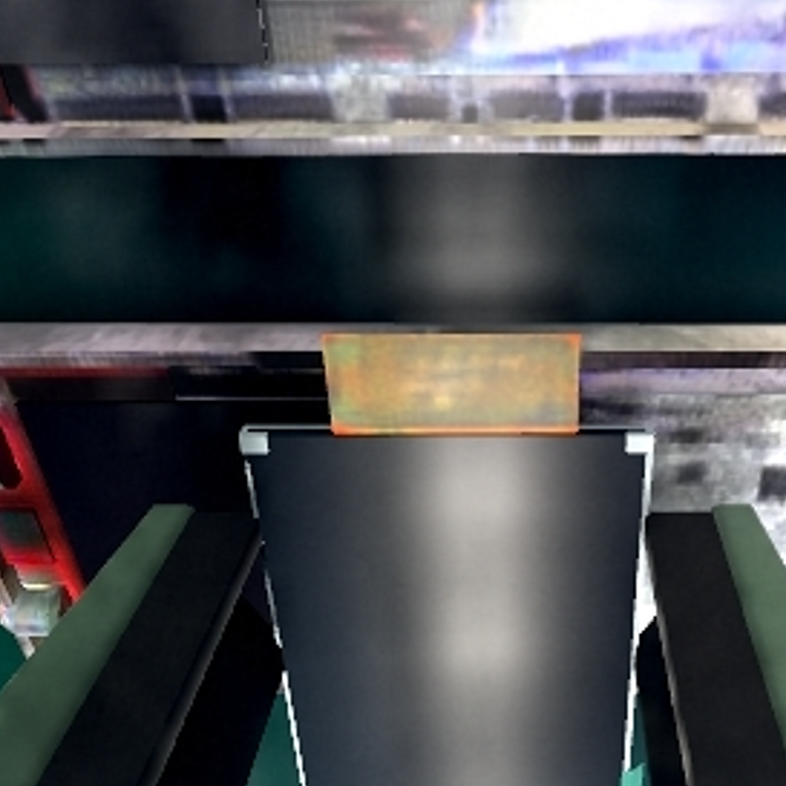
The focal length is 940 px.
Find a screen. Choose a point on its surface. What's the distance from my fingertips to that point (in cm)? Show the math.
Where the fingertips would meet: pixel (457, 582), depth ≈ 10.9 cm
Screen: pixel (410, 626), depth ≈ 10.8 cm
Ahead = object depth − fingertip depth = 10.8 − 10.9 = -0.1 cm
Right of the fingertips ≈ -0.5 cm
Down from the fingertips ≈ 0.5 cm
Straight-line distance = √(ahead² + right² + down²) = √((-0.1)² + (-0.5)² + 0.5²) = 0.7 cm
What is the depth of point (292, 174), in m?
0.102
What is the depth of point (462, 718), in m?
0.116
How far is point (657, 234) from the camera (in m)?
0.107
